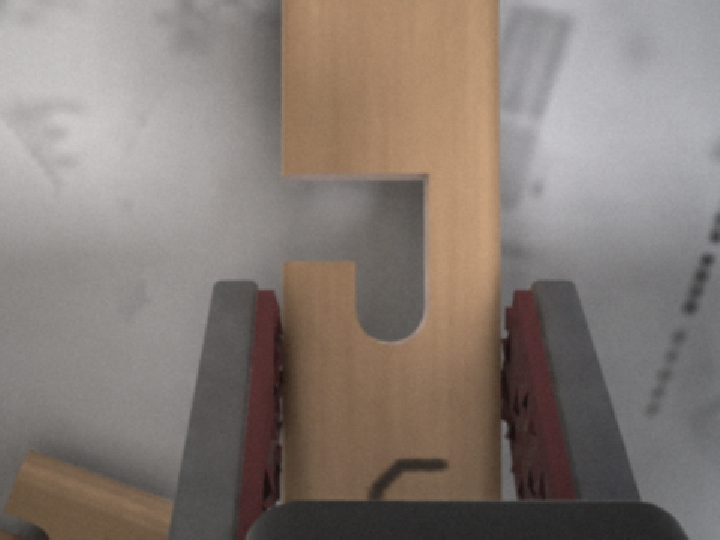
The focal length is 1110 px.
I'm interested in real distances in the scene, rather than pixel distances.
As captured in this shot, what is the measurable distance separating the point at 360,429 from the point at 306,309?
0.016 meters

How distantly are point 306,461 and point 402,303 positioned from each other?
0.169 feet

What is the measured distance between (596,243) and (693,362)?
28 millimetres

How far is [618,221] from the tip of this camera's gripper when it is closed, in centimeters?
5.7

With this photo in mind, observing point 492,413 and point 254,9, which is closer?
point 492,413

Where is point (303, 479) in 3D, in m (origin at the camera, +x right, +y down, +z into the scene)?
(-0.007, 0.026, 0.139)

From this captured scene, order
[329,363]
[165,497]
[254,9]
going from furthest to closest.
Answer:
[165,497] > [254,9] > [329,363]

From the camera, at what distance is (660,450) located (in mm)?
195

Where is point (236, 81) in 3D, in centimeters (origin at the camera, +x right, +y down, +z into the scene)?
(-1.9, -2.9, 17.3)

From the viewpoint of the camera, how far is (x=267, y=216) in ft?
0.590

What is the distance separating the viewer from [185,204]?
0.179m

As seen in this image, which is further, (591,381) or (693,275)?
(693,275)

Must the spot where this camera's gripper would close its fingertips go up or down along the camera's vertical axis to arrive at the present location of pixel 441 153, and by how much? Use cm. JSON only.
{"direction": "up", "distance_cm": 2.3}

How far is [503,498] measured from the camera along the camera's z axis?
0.197 meters

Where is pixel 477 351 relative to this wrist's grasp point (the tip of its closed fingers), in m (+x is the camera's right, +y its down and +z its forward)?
(0.011, 0.002, -0.002)

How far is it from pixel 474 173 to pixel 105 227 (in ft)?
0.225

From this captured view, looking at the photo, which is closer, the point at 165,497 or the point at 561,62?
the point at 561,62

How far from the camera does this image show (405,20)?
140 mm

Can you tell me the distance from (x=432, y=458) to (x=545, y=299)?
2.5cm

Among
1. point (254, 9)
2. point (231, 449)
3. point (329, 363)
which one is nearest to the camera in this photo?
point (231, 449)

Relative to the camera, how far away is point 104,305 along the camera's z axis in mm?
184

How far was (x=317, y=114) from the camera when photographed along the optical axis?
0.140 m

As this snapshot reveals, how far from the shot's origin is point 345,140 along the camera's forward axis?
5.51 inches

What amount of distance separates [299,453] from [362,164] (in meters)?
0.037

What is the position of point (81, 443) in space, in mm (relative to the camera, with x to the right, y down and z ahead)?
(-48, 30, 192)

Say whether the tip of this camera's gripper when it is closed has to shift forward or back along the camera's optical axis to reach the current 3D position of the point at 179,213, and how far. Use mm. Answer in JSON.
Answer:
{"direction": "forward", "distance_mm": 38}

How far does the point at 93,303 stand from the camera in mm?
184
